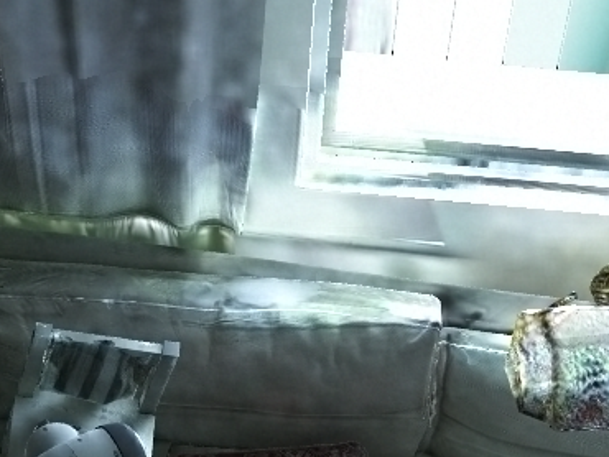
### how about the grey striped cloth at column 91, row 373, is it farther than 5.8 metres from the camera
No

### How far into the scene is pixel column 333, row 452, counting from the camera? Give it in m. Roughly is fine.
4.5

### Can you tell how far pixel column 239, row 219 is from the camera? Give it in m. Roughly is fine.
4.6

